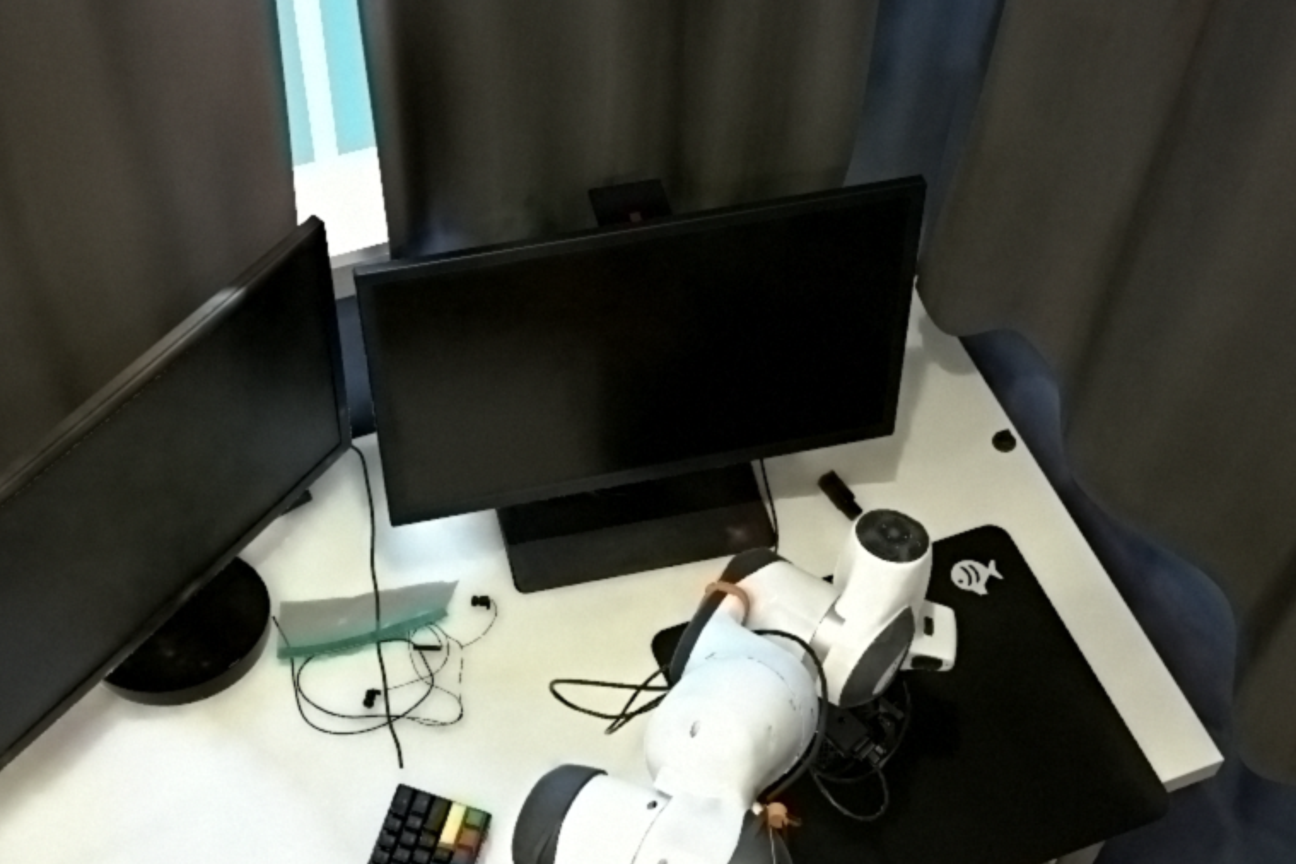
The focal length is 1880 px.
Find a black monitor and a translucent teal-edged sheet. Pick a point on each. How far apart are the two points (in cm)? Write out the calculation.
Black monitor: pixel (175, 605), depth ≈ 197.6 cm
Translucent teal-edged sheet: pixel (345, 618), depth ≈ 209.2 cm
Gap across the image ≈ 16.3 cm
Depth gap = 209.2 − 197.6 = 11.6 cm
Distance = √(gap across the image² + depth gap²) = √(16.3² + 11.6²) = 20.0 cm
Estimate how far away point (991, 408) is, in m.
2.292
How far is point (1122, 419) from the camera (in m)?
1.944
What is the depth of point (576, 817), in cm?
138.4
